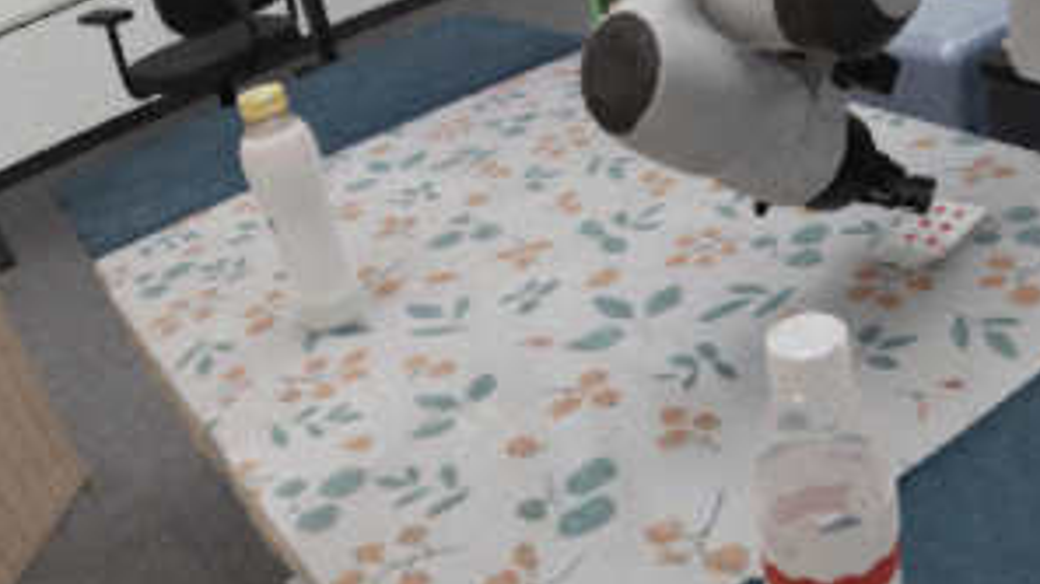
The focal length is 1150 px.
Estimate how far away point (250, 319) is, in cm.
102.1
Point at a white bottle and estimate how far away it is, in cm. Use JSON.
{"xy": [320, 298], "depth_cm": 95.1}
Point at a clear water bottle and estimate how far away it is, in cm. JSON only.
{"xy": [817, 477], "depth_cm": 42.4}
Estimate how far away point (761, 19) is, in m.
0.65
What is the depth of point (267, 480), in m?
0.79
